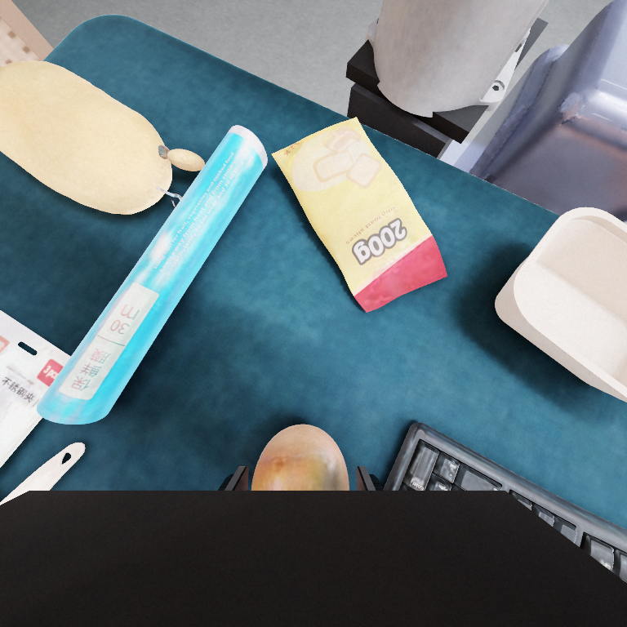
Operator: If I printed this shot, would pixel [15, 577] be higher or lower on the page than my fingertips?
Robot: Pixel [15, 577] is lower in the shot.
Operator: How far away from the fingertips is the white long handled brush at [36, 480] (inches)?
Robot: The white long handled brush at [36, 480] is 9.2 in away.
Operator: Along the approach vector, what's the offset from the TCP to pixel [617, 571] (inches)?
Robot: 0.2 in ahead.
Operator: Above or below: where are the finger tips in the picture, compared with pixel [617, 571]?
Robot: The finger tips appear above pixel [617, 571] in the picture.
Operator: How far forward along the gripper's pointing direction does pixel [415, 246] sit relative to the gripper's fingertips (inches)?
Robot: 0.4 in.
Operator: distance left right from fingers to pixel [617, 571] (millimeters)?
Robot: Around 249 mm right.
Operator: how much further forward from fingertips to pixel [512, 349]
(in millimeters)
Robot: Pixel [512, 349] is 27 mm ahead.
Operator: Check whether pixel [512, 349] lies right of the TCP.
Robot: Yes
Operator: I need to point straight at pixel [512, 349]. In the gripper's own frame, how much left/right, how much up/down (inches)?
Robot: The sideways and vertical offset from the gripper's axis to pixel [512, 349] is 8.3 in right and 3.9 in up.
